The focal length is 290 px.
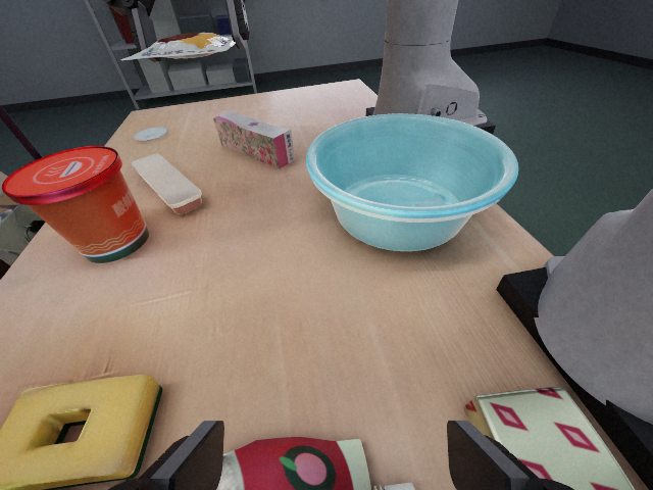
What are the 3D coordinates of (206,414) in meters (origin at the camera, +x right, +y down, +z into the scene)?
(-0.098, 0.138, 0.240)

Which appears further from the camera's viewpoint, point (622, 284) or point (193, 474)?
point (622, 284)

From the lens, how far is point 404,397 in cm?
24.1

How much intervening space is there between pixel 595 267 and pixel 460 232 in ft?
0.561

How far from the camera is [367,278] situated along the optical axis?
33.4 centimetres

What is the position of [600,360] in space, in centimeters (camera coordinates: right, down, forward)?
(19.4, 8.2, 20.8)

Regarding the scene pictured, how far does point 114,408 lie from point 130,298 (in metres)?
0.142

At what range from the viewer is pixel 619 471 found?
0.181m

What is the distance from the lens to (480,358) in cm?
26.1

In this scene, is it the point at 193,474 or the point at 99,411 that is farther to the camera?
the point at 99,411

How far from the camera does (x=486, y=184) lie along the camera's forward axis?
13.98 inches

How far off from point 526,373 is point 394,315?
11.8 cm

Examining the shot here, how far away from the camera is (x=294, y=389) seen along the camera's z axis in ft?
0.821

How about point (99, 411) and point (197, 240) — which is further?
point (197, 240)

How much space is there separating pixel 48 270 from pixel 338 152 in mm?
407

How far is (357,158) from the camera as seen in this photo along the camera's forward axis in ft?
1.482

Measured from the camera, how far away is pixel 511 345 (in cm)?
26.8
